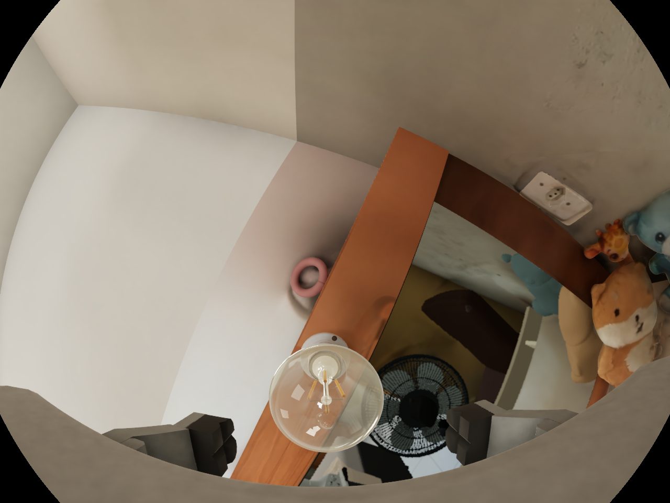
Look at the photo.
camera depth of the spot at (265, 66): 0.295 m
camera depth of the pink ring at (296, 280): 0.364 m
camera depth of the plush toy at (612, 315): 0.220 m
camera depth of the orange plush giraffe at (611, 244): 0.245 m
